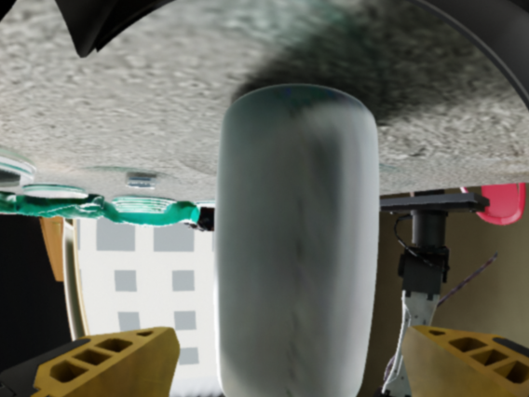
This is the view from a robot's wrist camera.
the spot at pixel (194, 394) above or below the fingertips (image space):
Below.
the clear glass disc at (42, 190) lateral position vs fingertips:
347 millimetres left.
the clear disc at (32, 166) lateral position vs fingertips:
228 millimetres left.
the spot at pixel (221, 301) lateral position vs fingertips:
27 millimetres left.
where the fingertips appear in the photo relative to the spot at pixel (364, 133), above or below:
Below.
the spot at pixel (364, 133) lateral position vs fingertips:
27 millimetres right.
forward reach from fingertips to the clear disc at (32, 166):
77 millimetres.
